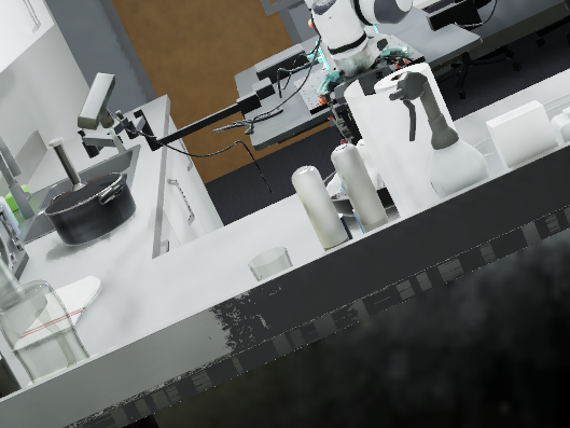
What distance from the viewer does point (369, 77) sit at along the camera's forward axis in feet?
8.05

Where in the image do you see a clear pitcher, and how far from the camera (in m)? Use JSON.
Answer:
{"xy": [57, 341], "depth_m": 2.047}

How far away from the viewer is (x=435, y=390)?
2181mm

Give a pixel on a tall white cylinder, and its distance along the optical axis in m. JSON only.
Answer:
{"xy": [323, 225], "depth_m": 2.004}

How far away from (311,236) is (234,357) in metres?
0.41

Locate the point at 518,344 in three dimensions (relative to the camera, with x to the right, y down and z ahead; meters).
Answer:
(0.440, 0.246, 2.169)

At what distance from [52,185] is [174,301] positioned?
6.616ft

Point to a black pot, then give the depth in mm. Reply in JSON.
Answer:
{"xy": [93, 218], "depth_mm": 3148}

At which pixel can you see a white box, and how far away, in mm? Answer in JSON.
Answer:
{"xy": [520, 134], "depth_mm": 1929}

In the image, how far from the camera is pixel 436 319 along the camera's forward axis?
2.14m

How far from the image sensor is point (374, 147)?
2101 millimetres

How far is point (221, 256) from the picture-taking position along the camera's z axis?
2527mm

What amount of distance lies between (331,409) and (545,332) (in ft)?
1.41

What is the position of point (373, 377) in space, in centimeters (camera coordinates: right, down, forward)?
(16.7, 30.9, 216.4)

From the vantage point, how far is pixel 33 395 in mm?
1977

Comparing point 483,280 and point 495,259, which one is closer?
point 495,259

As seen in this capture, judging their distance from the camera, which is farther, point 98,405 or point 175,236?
point 175,236

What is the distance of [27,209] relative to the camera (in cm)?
386.5

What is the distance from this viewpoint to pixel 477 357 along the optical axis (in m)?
2.17

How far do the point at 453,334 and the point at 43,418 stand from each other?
2.516ft

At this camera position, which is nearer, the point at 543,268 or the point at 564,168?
the point at 564,168
